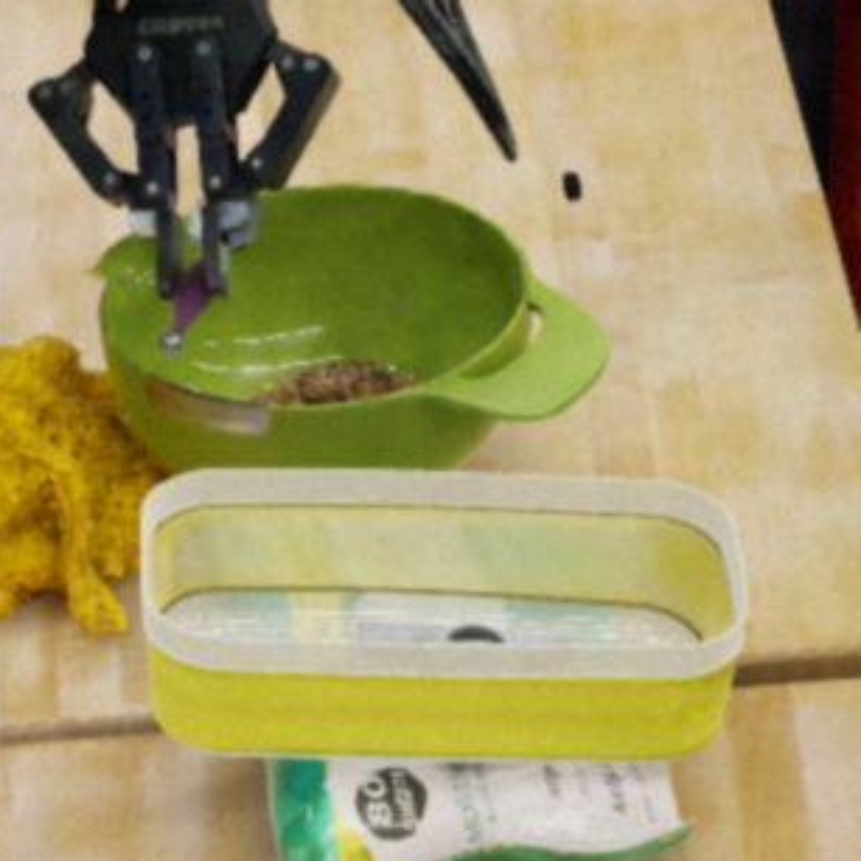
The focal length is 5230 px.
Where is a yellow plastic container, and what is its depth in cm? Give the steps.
Pixel: (654, 624)
Opposite edges: (143, 615), (748, 615)
Size in pixels = 748 - 143 = 605 px
Real size ≈ 24.0 cm
Depth = focal length · real size / size in pixels = 5230 · 24.0 / 605 = 207.5 cm
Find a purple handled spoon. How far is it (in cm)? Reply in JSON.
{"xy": [169, 343], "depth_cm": 213.8}
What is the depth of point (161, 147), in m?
2.192
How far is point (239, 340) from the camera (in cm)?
235.9
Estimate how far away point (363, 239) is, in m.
2.353
